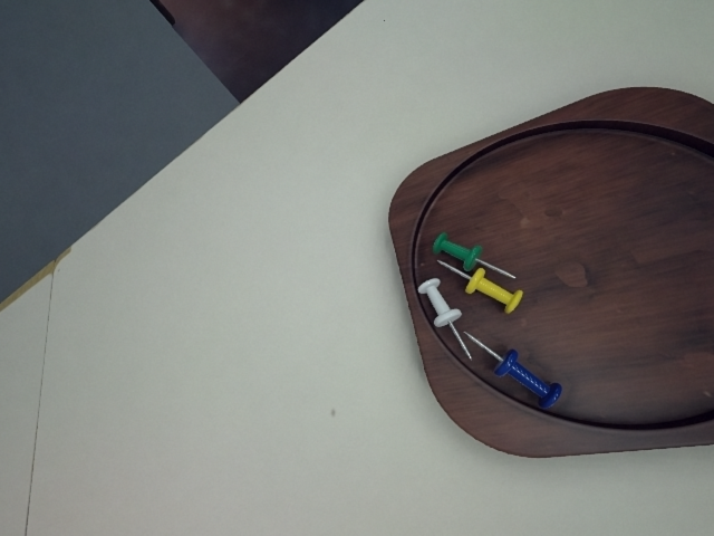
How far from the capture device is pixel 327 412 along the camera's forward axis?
95 mm

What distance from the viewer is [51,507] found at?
12.9 cm

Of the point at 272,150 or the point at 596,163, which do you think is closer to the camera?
the point at 596,163

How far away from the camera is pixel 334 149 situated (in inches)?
5.27

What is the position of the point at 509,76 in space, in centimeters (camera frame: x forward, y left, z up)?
(11.0, -6.3, 7.9)

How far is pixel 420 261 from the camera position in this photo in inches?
3.44

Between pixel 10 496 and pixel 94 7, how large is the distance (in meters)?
0.618

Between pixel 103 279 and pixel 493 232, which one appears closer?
pixel 493 232

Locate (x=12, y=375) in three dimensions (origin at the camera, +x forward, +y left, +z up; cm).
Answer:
(17.8, 23.0, -7.2)

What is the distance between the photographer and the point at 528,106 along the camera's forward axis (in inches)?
4.04

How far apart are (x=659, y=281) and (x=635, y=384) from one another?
25mm

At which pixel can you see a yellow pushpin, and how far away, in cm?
(472, 286), 7.2 cm

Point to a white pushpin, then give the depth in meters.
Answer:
(444,313), 0.072 meters

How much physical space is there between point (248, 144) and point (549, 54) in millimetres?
154

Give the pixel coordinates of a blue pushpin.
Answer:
(546, 396)

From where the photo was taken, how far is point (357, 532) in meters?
0.080

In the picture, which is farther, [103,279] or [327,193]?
[103,279]

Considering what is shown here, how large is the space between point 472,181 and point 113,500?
198 mm

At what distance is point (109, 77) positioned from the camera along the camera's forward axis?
1.432 feet

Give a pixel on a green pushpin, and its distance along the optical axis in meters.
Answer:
(464, 255), 0.077 meters

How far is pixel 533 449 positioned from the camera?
0.061m
